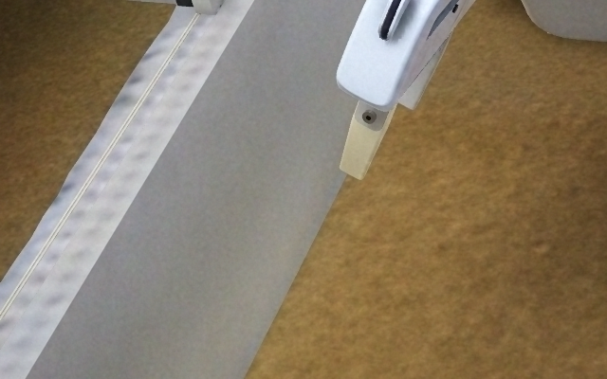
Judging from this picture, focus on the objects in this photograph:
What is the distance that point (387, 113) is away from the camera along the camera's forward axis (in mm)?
1007

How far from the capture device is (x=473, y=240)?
137.7 cm

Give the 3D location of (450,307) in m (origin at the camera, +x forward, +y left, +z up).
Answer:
(1.335, -0.111, -0.089)

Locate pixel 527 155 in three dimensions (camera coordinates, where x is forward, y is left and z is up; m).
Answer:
(1.427, -0.181, 0.027)

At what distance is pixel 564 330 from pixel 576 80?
271mm

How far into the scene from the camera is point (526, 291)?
4.351 feet

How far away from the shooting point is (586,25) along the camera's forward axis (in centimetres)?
148.6

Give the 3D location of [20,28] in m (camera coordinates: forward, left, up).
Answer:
(1.315, 0.211, 0.120)

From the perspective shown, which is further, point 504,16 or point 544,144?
point 504,16

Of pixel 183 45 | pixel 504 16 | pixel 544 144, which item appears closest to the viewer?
pixel 183 45

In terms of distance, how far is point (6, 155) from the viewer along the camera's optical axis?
1209 mm

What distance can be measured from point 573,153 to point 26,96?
1.462ft

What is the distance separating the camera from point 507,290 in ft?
4.369

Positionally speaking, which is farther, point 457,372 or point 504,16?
point 504,16

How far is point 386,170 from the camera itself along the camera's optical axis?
1459 millimetres

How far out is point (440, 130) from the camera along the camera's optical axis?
1.475m

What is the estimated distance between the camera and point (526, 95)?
1478 millimetres

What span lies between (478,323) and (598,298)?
0.297 feet

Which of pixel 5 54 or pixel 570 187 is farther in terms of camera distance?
pixel 570 187

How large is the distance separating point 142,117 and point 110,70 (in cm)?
6.3

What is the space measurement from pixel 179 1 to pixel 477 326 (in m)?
0.326

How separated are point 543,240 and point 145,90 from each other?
1.119ft

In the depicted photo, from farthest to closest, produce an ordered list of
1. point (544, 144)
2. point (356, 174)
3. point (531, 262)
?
point (544, 144), point (531, 262), point (356, 174)
